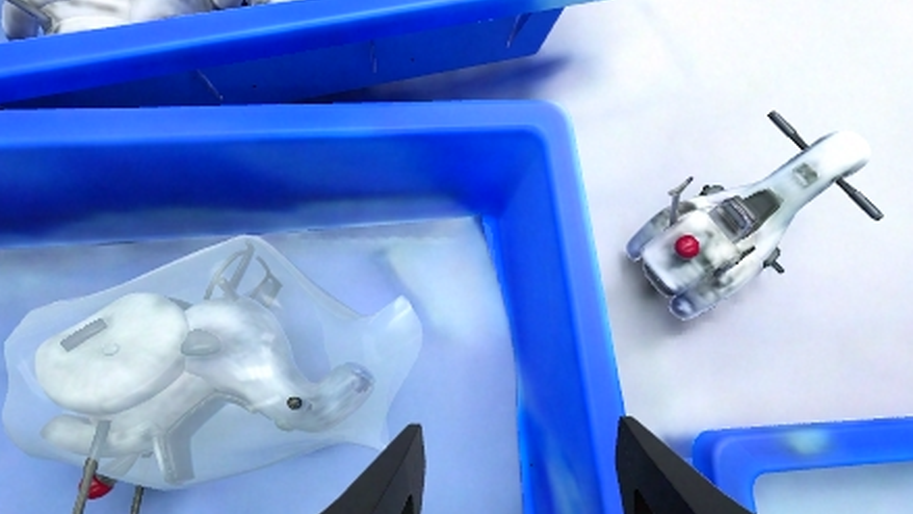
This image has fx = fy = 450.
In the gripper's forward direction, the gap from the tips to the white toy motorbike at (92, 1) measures 16.3 cm.
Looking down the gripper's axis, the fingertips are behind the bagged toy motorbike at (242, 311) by 7.5 cm.
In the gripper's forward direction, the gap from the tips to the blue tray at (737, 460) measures 5.9 cm.
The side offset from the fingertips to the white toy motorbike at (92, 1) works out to 20.2 cm left.
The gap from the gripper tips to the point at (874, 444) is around 18.6 cm.
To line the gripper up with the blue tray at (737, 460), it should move 9.3 cm right and 6.7 cm down.
